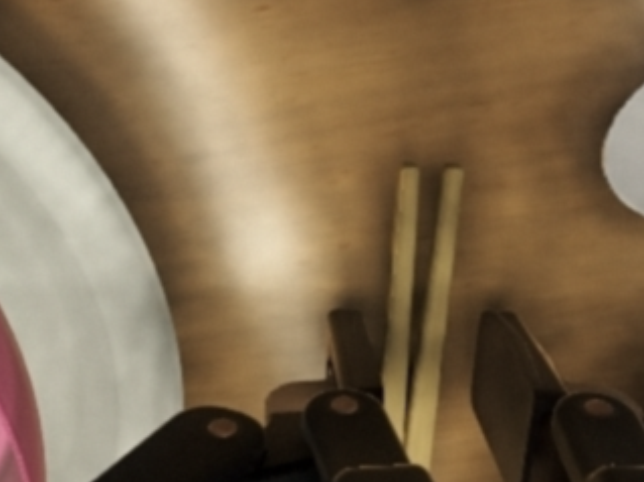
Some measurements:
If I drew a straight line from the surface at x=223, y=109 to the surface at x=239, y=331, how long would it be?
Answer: around 0.043 meters
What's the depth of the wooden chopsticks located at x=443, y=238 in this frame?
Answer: around 0.155 meters
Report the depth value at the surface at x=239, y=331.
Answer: around 0.165 meters
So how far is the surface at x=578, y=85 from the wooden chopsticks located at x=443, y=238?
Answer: around 0.035 meters
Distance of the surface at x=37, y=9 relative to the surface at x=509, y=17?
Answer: around 0.079 meters
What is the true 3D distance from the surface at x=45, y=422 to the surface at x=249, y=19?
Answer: around 0.088 meters
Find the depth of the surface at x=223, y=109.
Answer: around 0.151 meters
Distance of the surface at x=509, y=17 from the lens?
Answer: around 0.149 meters
